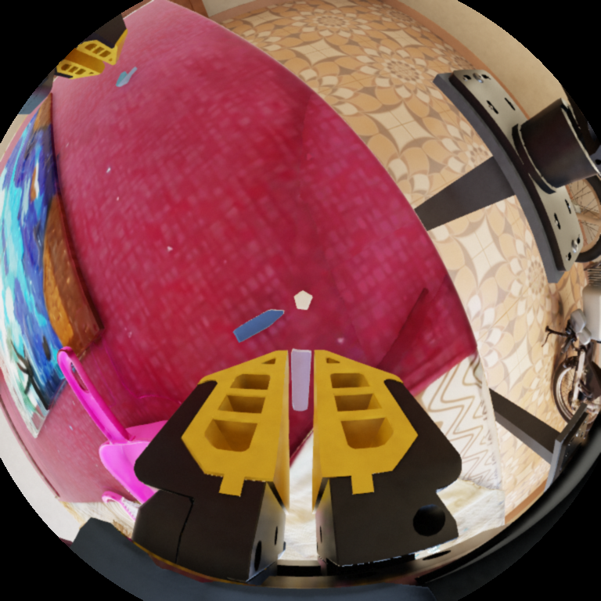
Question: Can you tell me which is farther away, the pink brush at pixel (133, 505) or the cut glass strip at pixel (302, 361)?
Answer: The pink brush is further.

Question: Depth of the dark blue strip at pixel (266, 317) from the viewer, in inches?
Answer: Roughly 5.0 in.

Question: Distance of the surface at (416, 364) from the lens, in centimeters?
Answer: Approximately 13.1 cm.

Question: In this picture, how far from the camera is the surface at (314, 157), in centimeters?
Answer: Looks like 12.3 cm.

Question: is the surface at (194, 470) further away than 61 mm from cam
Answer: no

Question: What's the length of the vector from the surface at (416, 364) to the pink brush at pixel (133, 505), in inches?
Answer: About 13.1 in, straight-line.

